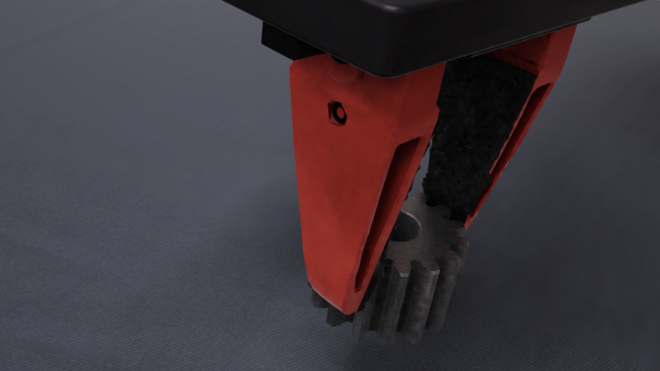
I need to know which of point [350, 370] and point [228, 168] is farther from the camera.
point [228, 168]
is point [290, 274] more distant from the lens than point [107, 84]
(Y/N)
N
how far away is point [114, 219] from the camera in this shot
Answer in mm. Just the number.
274
